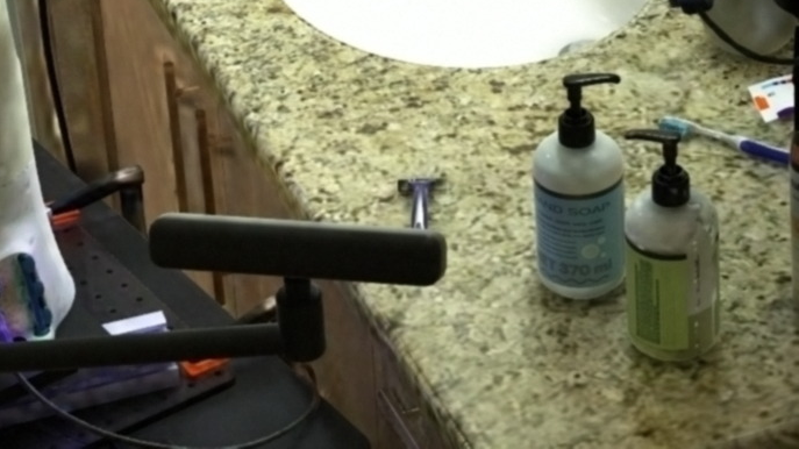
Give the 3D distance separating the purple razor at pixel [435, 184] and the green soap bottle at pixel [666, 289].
Approximately 0.3 m.
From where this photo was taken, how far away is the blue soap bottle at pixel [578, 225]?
Around 2.3 m.
